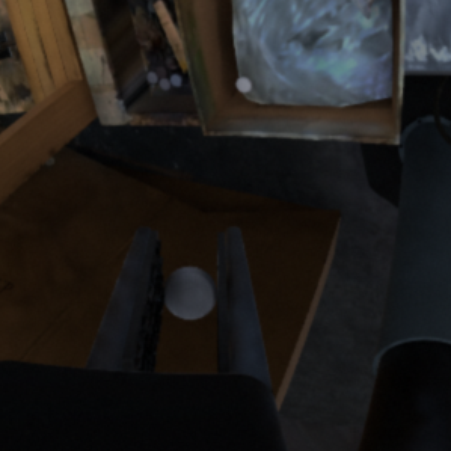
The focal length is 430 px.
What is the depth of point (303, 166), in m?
1.427
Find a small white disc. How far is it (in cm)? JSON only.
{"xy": [192, 282], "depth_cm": 12.7}
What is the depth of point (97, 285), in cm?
107.5
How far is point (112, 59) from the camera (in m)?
0.469
